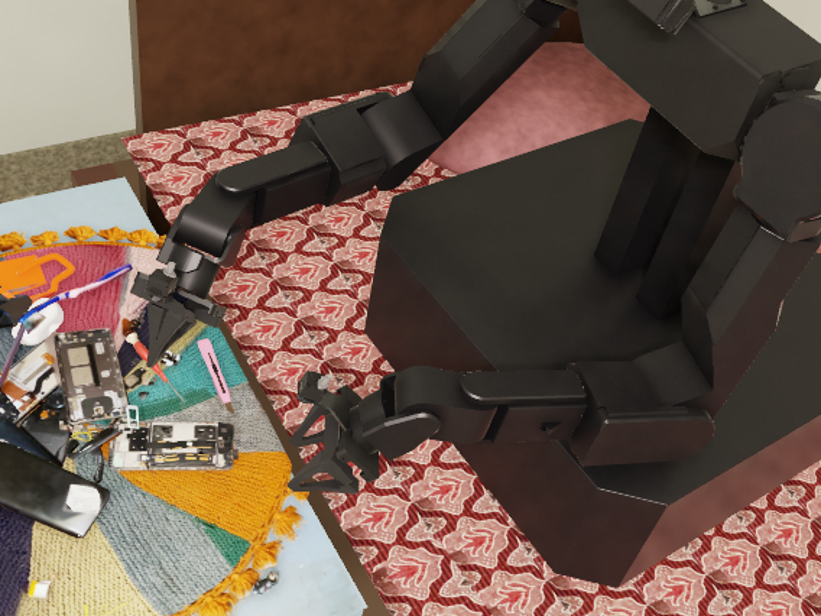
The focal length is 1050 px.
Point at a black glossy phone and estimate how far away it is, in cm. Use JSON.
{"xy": [31, 489], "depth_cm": 121.9}
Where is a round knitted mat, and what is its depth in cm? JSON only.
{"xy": [211, 547], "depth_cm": 122.6}
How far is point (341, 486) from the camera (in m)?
1.17
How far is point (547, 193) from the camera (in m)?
1.60
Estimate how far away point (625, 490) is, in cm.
125.9
